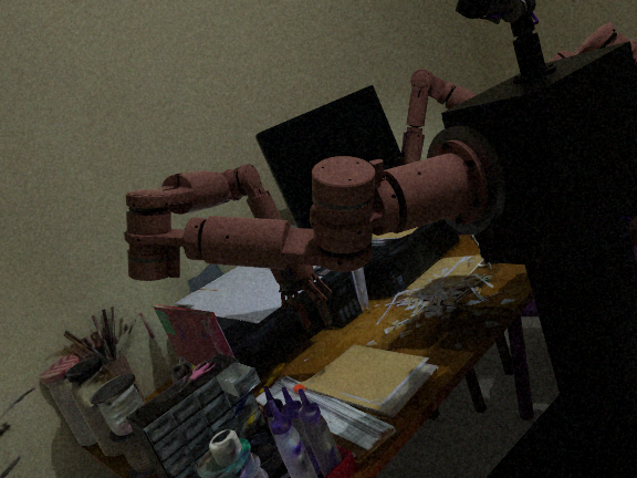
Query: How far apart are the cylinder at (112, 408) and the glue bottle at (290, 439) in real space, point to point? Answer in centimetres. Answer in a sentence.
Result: My estimate is 40.5 centimetres.
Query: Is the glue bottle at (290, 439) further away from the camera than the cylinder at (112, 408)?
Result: no
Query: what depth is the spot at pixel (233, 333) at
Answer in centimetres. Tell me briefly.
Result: Roughly 121.2 centimetres from the viewpoint.
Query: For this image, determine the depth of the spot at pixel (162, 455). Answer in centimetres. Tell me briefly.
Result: Depth: 90.5 centimetres.
